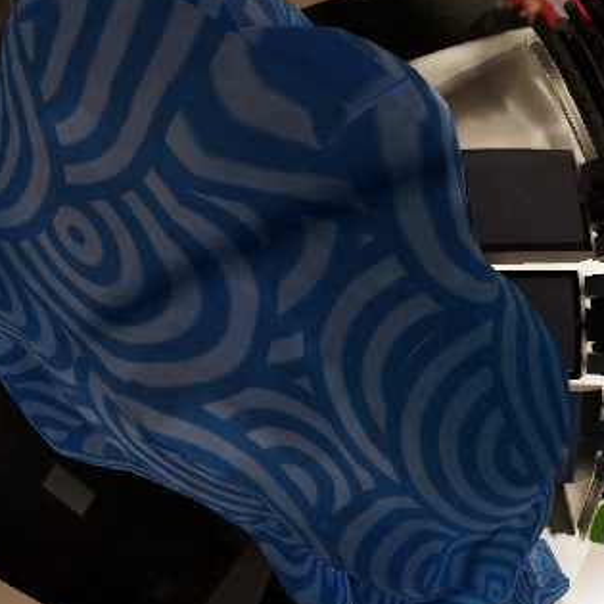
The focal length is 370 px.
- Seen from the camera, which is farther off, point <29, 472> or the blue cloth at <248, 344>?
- Point <29, 472>
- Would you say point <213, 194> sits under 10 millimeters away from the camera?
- No
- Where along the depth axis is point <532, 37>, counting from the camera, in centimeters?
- 44.2 centimeters
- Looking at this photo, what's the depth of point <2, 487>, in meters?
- 0.102 meters
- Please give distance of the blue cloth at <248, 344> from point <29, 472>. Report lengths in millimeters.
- 143 millimeters
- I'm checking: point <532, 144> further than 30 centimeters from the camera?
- Yes
